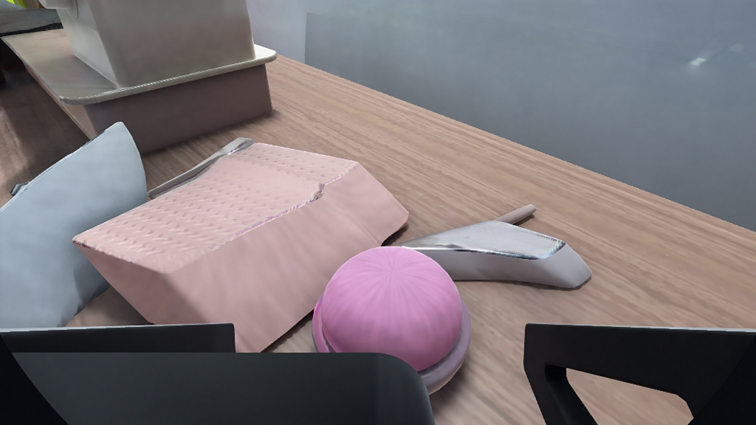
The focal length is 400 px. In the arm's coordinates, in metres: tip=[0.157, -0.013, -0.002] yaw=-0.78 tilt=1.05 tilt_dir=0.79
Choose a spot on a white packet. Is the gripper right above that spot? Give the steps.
White packet: at (495, 242)
Spot straight below the gripper: below the image
Offset right in the image: about 0.062 m
Offset up in the image: about 0.089 m
Image right, in the arm's axes = (cos(yaw), sin(yaw)) = (cos(-0.78), sin(-0.78)) = (0.711, -0.703)
Image up, in the arm's axes = (-sin(yaw), cos(yaw)) = (0.703, 0.711)
Move = offset right * image right + offset up * image up = 0.062 * (0.711, -0.703) + 0.089 * (0.703, 0.711) = (0.107, 0.020) m
Goal = tip + move = (0.157, -0.013) + (0.107, 0.020) = (0.264, 0.007) m
Length of the move = sqrt(0.107^2 + 0.020^2) = 0.109 m
Lined up (within 0.02 m)? 0.109 >= 0.02, so no
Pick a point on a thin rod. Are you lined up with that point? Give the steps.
Thin rod: at (512, 218)
Spot straight below the gripper: below the image
Offset right in the image: about 0.083 m
Offset up in the image: about 0.125 m
Image right, in the arm's axes = (cos(yaw), sin(yaw)) = (cos(-0.78), sin(-0.78)) = (0.711, -0.703)
Image up, in the arm's axes = (-sin(yaw), cos(yaw)) = (0.703, 0.711)
Move = offset right * image right + offset up * image up = 0.083 * (0.711, -0.703) + 0.125 * (0.703, 0.711) = (0.147, 0.031) m
Goal = tip + move = (0.157, -0.013) + (0.147, 0.031) = (0.304, 0.018) m
Length of the move = sqrt(0.147^2 + 0.031^2) = 0.150 m
Lined up (within 0.02 m)? 0.150 >= 0.02, so no
